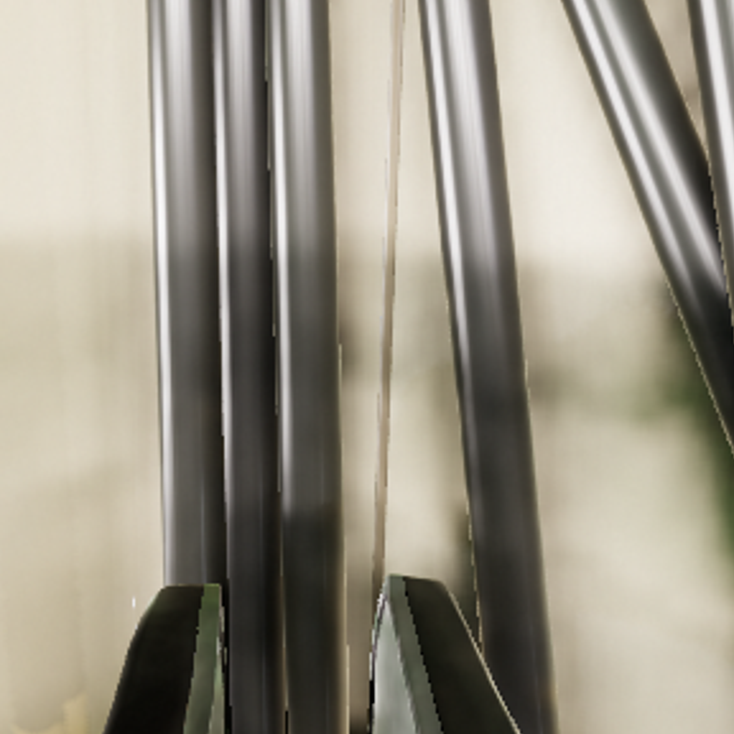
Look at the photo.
Q1. Can you tell how far the surface at (330, 615) is from the camera in centimeters? Roughly is fine. Write numbers in words.
A1. eleven centimetres

Q2. distance from the surface at (39, 717) to the surface at (225, 253) in centimeters? Roughly is fine. Write numbers in words.
A2. six centimetres

Q3. Between the surface at (505, 452) and the surface at (39, 717), what's closest to the camera?
A3. the surface at (505, 452)

Q4. Depth reading at the surface at (174, 437) in centimeters? Roughly is fine. Write numbers in words.
A4. ten centimetres

Q5. what's the real distance the surface at (505, 452) to the surface at (516, 47)
(in centimeters) Roughly is fine. Write numbers in words.
A5. four centimetres

Q6. Estimate the distance from the camera to the surface at (225, 253). (in centimeters) Roughly is fine. Write numbers in words.
A6. ten centimetres

Q7. Where along the depth axis is the surface at (516, 47), counting from the camera in centimeters? Roughly is fine. Write numbers in words.
A7. nine centimetres

